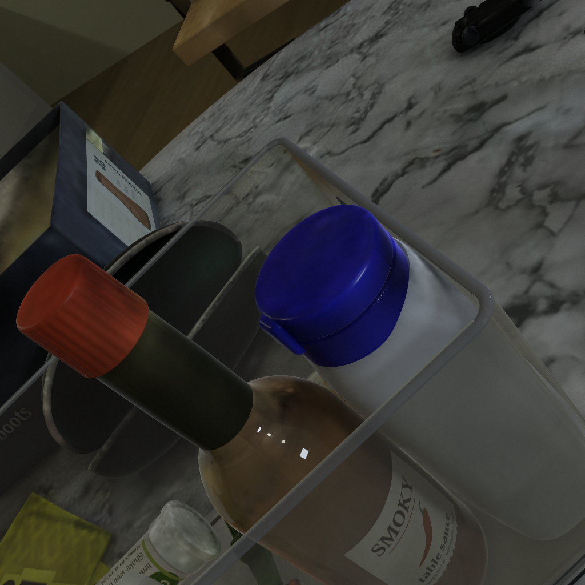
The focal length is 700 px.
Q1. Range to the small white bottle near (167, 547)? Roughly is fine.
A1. 12 inches

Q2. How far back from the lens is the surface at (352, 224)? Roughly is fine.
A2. 7 inches

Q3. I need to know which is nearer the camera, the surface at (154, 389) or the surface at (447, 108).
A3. The surface at (154, 389)

